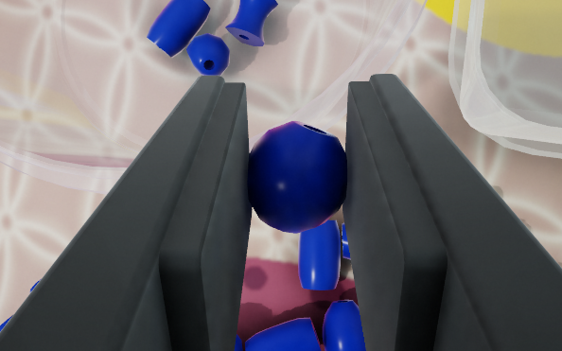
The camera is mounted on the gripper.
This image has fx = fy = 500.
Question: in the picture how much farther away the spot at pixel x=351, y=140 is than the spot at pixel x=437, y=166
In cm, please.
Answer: Approximately 2.2 cm

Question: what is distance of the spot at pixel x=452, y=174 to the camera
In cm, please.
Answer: Approximately 4.4 cm

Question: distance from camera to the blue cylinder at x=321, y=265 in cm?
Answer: Approximately 16.8 cm

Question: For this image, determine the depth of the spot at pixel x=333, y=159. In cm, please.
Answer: Approximately 7.0 cm

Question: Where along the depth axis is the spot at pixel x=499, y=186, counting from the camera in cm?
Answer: Approximately 17.7 cm

